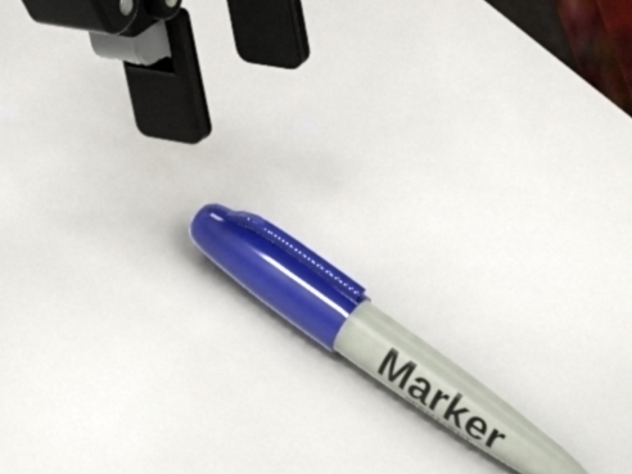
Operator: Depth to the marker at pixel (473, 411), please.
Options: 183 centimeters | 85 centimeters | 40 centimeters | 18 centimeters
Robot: 85 centimeters
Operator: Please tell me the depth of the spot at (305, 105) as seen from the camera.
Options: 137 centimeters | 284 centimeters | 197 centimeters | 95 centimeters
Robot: 95 centimeters
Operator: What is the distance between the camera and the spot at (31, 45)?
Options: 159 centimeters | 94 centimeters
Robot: 94 centimeters
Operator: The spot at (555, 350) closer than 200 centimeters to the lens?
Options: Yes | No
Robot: Yes
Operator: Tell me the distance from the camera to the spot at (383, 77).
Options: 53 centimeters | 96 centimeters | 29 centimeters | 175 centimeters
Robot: 96 centimeters
